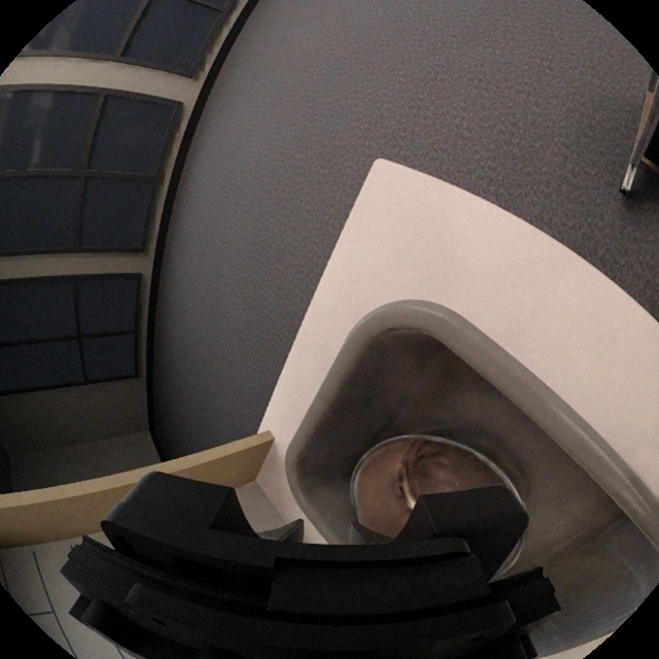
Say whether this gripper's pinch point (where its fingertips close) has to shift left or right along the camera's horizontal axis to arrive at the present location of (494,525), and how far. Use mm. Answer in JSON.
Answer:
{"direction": "right", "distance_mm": 29}

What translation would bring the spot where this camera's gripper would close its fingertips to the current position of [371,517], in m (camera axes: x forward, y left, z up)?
(0.049, -0.032, -0.033)

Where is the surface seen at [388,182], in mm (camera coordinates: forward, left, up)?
(125, -29, 71)

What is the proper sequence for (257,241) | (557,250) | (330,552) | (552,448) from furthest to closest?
1. (257,241)
2. (552,448)
3. (557,250)
4. (330,552)

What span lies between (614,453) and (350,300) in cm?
14.2

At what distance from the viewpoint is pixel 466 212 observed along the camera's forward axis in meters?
0.101

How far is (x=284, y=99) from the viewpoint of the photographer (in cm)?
113.5

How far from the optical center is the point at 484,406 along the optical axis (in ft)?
0.524

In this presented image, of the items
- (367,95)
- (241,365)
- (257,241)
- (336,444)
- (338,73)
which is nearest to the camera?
(336,444)

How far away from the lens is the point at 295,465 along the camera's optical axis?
0.188 m

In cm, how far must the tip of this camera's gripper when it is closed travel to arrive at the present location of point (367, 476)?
5.9

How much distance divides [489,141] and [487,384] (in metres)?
0.765

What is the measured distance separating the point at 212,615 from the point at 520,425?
18.2cm

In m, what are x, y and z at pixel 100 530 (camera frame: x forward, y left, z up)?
(0.130, 0.176, -0.155)

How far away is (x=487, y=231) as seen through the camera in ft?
0.317

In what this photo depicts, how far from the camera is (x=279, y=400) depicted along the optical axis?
200 mm

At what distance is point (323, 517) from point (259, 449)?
7.2 centimetres

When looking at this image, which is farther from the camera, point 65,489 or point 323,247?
point 323,247

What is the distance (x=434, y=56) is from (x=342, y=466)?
1.163 meters

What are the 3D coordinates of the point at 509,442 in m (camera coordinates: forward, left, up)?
(0.148, -0.114, -0.072)

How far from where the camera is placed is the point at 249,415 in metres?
1.525

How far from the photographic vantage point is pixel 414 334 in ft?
0.475

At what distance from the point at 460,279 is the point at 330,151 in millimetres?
1092

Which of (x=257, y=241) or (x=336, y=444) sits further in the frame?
(x=257, y=241)

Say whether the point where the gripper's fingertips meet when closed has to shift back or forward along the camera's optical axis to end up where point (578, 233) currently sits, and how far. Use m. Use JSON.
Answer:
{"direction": "forward", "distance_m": 0.336}

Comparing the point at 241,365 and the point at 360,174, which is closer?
the point at 360,174

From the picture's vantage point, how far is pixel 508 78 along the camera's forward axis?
1.572 feet
